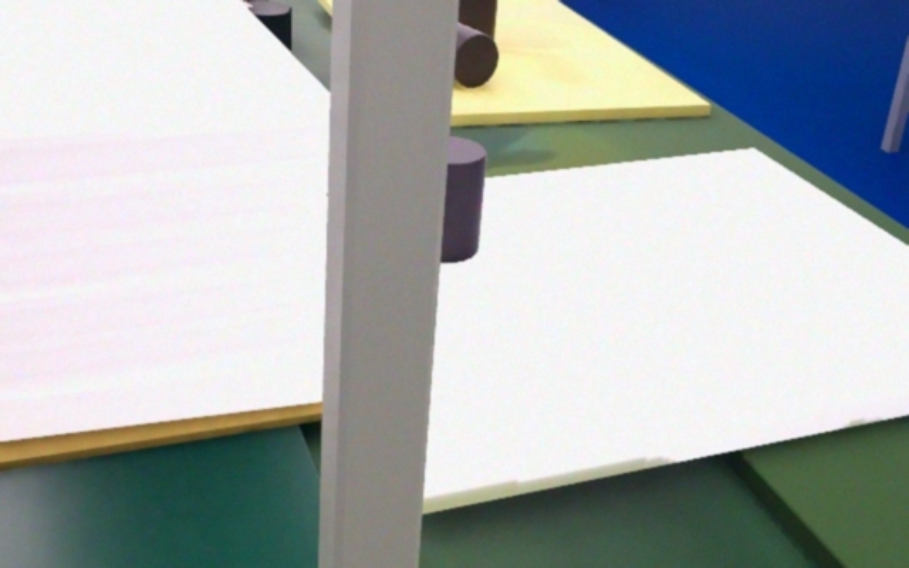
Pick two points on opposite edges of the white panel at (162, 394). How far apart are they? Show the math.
Real size ≈ 4.6 cm
Edge pixels: (158, 359), (165, 421)
Size in the image = √((165 − 158)² + (421 − 359)²) = 62 px
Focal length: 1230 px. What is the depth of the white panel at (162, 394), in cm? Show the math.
Depth = focal length × real size ÷ size in the image = 1230 × 4.6 ÷ 62 = 91.3 cm
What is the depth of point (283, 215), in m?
0.88
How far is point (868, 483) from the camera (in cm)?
91.1
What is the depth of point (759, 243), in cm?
122.8
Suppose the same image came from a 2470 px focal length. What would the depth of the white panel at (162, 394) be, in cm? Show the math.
Depth = focal length × real size ÷ size in the image = 2470 × 4.6 ÷ 62 = 183.3 cm
